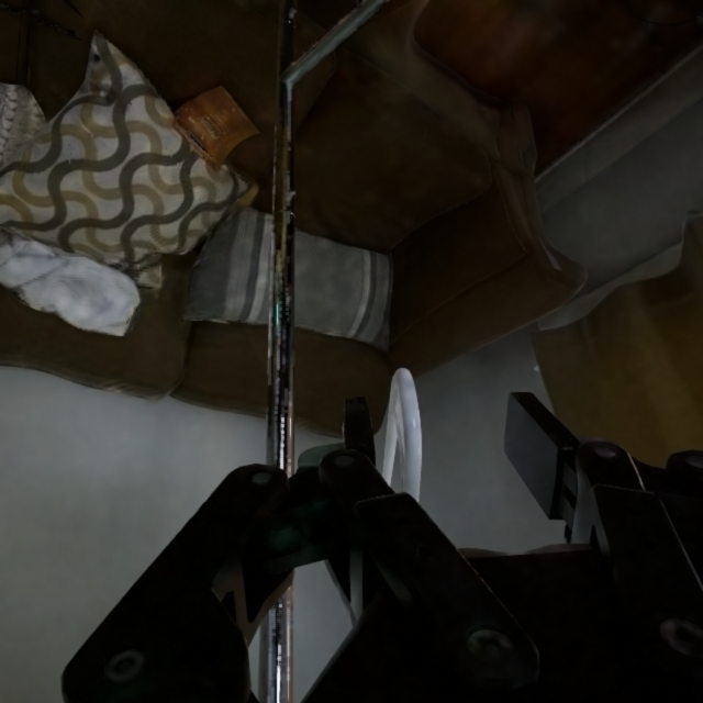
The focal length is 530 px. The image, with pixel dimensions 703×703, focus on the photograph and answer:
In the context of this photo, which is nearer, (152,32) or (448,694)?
(448,694)

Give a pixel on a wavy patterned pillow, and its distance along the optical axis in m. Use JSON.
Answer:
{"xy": [122, 132], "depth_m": 1.051}

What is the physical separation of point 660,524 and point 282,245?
494 millimetres

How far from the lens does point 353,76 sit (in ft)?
3.832

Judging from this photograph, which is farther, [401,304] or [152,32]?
[401,304]

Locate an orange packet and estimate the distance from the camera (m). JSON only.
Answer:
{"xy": [208, 109], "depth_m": 1.130}

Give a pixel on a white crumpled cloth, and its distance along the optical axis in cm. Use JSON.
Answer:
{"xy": [110, 296], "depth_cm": 126.4}

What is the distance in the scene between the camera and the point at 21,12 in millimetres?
985

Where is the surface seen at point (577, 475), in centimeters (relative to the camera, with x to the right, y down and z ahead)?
(5.1, 2.8, 12.1)

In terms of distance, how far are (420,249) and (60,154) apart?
3.307ft

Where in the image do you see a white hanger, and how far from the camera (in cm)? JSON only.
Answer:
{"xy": [404, 393], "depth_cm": 18.8}

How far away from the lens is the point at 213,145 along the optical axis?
1175 mm

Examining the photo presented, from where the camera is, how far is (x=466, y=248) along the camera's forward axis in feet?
4.973

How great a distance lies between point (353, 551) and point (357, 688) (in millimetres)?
32

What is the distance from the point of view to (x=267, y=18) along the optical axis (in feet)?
3.348

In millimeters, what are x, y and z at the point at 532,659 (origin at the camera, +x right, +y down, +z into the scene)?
(22, 38, 65)

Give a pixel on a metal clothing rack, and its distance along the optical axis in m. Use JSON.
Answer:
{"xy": [282, 325], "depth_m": 0.502}

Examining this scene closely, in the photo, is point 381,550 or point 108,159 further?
point 108,159

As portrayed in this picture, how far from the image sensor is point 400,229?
1.567 meters

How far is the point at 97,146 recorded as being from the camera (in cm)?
105.0

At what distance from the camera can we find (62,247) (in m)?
1.155

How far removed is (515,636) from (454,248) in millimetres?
1544

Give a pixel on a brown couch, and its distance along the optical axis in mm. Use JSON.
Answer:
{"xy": [389, 156], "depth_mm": 1307}
